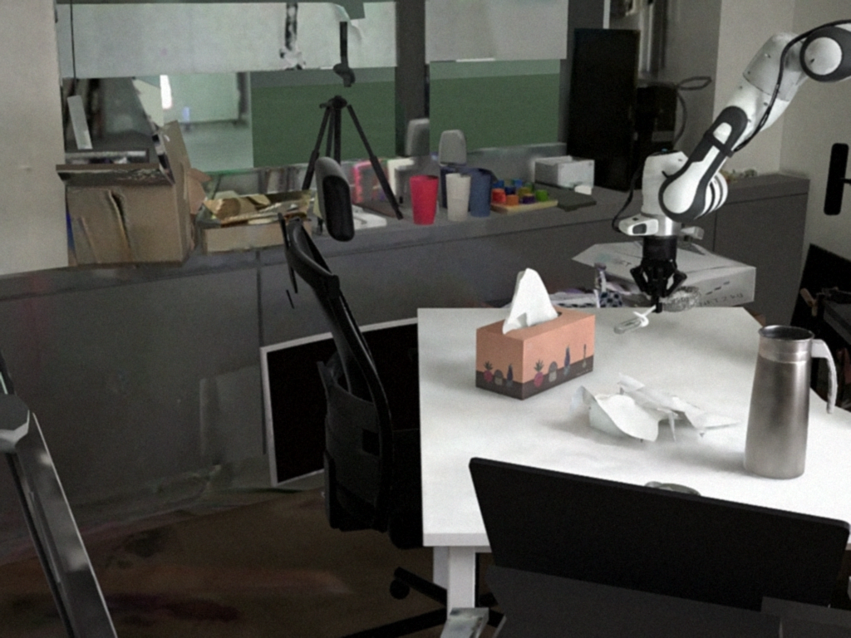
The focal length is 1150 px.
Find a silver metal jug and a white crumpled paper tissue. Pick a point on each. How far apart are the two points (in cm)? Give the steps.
Silver metal jug: at (778, 451), depth ≈ 180.8 cm
White crumpled paper tissue: at (611, 409), depth ≈ 197.6 cm
Difference across the image ≈ 24.2 cm
Depth difference = 197.6 − 180.8 = 16.8 cm
Distance = √(difference across the image² + depth difference²) = √(24.2² + 16.8²) = 29.5 cm
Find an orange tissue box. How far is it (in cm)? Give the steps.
Location: (501, 355)
Edge pixels: (527, 324), (546, 390)
Apparent size = √((546 − 527)² + (390 − 324)²) = 69 px
Real size ≈ 13.3 cm
Distance from the camera = focal length × real size / apparent size = 1150 × 13.3 / 69 = 221.7 cm
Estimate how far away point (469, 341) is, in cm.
253.2
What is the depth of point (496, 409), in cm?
212.5
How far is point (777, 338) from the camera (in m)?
1.844
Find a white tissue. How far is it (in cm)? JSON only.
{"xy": [526, 306], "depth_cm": 219.3}
